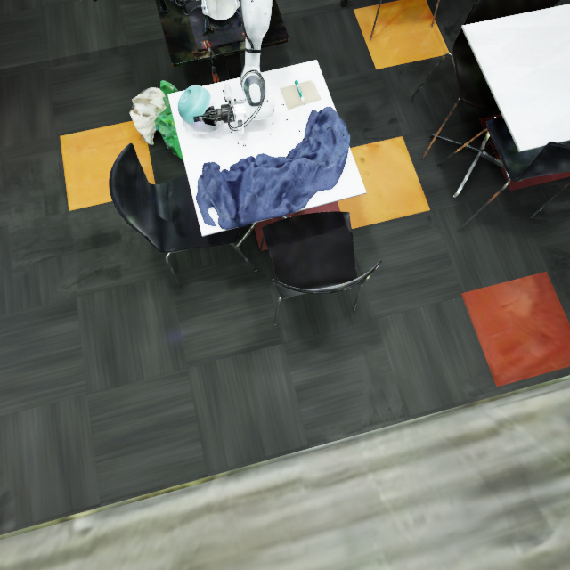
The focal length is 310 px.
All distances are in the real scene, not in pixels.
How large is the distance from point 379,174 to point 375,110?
523mm

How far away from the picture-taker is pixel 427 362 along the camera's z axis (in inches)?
77.31

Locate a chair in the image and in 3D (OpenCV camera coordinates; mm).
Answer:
(322, 263), at (198, -114, 1646)

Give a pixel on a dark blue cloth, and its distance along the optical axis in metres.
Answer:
[320, 146], 1.391 metres

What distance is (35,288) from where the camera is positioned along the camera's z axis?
204.7 cm

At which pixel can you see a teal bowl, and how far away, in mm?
[195, 100], 1339 mm

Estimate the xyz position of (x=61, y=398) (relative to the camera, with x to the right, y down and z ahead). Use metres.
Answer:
(-1.356, 0.688, 1.904)

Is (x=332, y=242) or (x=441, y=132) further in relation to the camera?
(x=441, y=132)

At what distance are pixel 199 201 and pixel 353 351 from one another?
1268 mm

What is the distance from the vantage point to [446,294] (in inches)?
80.93

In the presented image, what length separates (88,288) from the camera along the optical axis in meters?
2.05

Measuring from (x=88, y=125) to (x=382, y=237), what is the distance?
2.27 meters

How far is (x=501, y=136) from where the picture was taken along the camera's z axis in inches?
69.95

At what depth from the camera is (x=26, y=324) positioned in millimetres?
1997

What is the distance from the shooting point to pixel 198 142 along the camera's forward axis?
57.56 inches

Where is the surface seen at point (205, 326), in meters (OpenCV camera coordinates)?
(-0.507, 0.264, 2.002)

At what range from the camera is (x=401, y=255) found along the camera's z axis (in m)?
2.11

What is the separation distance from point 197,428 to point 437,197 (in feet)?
7.19

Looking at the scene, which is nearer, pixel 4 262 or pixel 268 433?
pixel 268 433

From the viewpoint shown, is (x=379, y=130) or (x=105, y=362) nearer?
(x=105, y=362)
